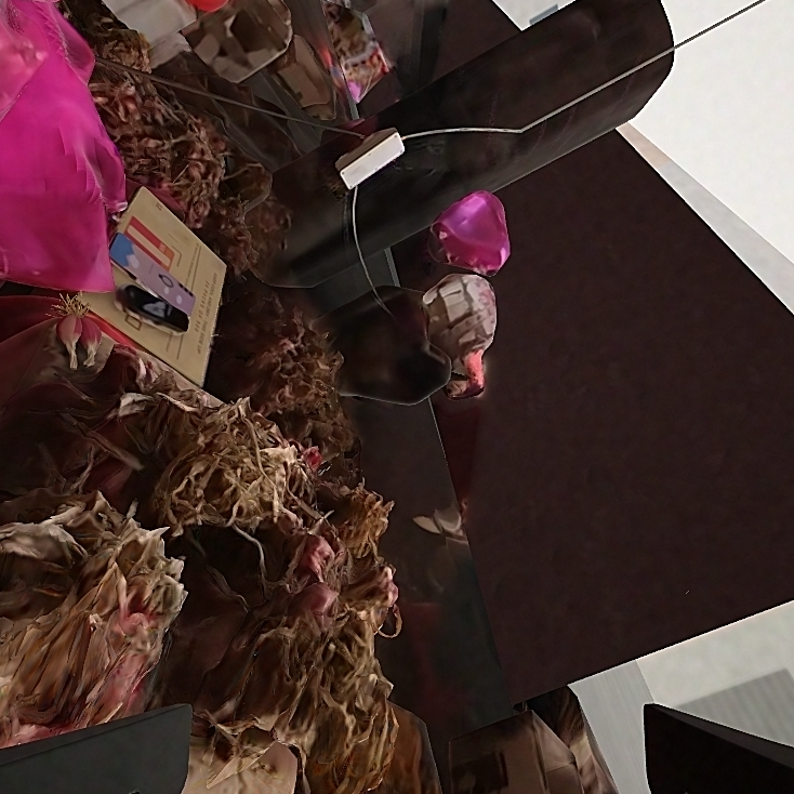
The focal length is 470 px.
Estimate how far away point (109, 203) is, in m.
0.764
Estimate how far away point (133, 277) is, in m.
0.777
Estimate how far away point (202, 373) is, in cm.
83.9
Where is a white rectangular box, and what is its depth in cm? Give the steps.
Location: (375, 148)
Opposite edges: (339, 177), (399, 135)
Size in pixels = √((399 - 339)² + (177 - 135)²) = 73 px
Real size ≈ 18.6 cm
Depth = focal length · real size / size in pixels = 470 · 18.6 / 73 = 119.8 cm
